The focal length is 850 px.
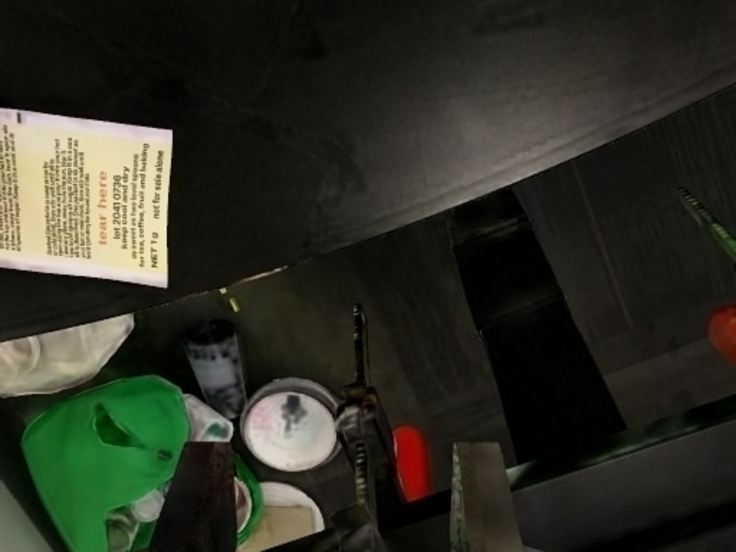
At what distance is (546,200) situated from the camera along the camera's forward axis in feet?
4.32

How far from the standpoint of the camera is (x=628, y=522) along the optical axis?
1.222 ft

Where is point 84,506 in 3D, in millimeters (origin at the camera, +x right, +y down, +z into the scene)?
(-446, 362, 1337)

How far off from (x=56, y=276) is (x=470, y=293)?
479 mm

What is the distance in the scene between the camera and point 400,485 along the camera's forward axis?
17.49 inches

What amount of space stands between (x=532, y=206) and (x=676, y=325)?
1.063 feet

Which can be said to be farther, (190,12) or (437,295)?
(437,295)

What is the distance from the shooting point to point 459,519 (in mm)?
134

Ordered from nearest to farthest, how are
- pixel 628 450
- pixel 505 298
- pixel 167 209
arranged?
1. pixel 167 209
2. pixel 628 450
3. pixel 505 298

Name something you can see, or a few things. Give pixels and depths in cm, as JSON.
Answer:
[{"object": "black tumbler", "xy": [223, 357], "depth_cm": 134.0}, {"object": "grey round dish", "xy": [286, 385], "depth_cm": 143.0}]

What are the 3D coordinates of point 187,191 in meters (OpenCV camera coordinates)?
(-0.061, -0.028, 0.287)

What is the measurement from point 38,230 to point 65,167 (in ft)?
0.08

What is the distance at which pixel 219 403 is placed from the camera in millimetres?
1379

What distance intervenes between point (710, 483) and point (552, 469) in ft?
0.22

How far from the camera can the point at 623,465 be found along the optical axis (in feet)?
1.19

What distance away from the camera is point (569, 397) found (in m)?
0.56

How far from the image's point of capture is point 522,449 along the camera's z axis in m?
0.54

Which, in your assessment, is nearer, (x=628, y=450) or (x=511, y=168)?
(x=511, y=168)
